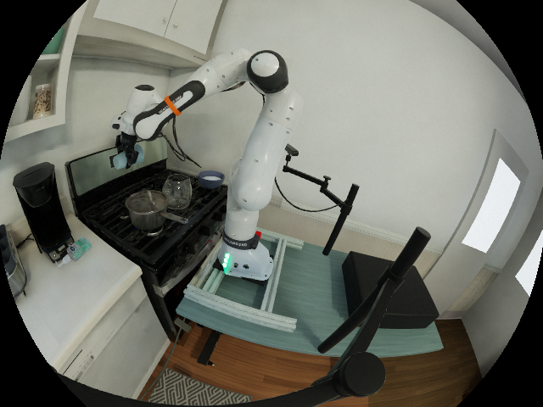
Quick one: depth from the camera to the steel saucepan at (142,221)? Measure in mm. 618 millimetres.
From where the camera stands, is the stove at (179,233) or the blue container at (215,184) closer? The stove.
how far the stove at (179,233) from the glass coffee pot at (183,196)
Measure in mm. 194 millimetres.
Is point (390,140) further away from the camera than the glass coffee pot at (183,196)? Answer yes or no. Yes.
